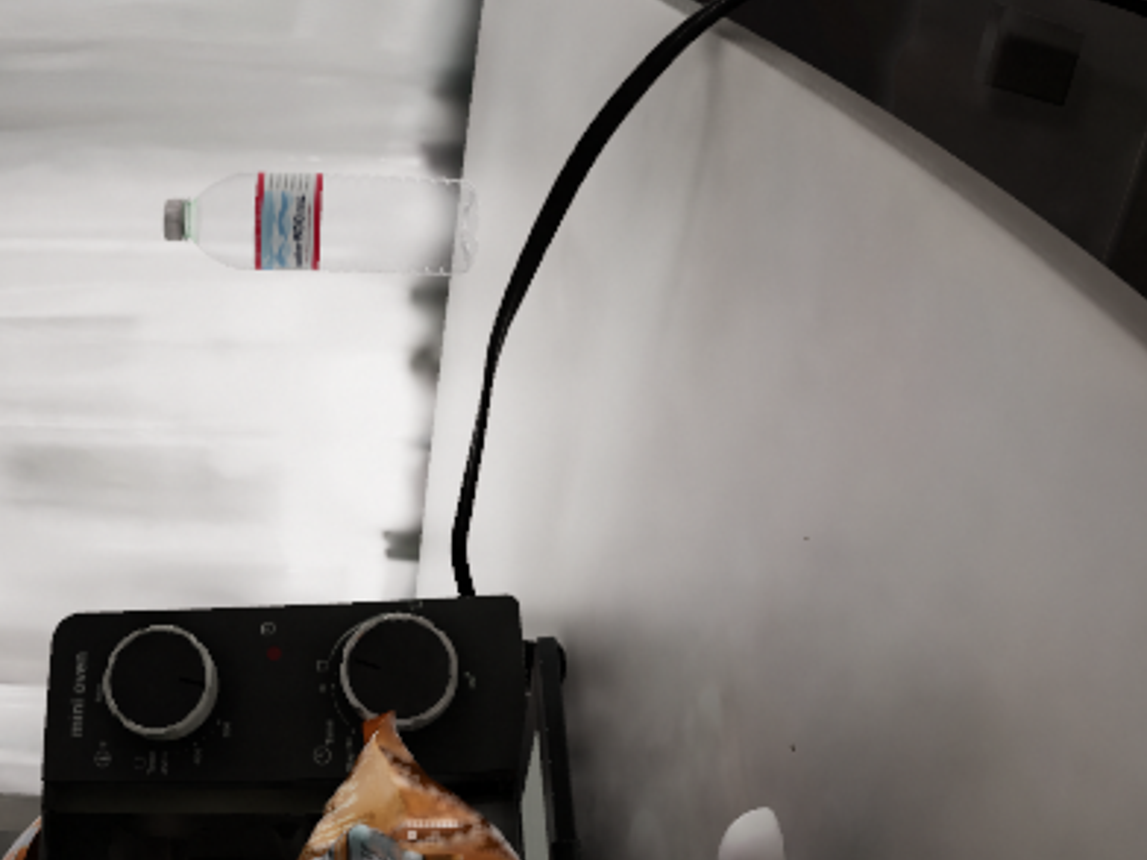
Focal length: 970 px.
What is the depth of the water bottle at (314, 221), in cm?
59.5
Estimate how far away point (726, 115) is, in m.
0.230
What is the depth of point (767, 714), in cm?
21.0
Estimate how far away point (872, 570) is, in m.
0.169
